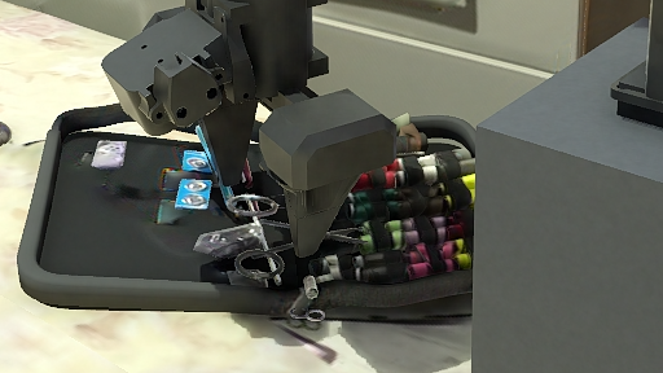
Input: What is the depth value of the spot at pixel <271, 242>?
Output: Approx. 86.9 centimeters
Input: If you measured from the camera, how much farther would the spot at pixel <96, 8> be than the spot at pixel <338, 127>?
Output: Approx. 125.8 centimeters
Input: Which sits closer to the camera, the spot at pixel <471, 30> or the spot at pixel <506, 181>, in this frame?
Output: The spot at pixel <506, 181>
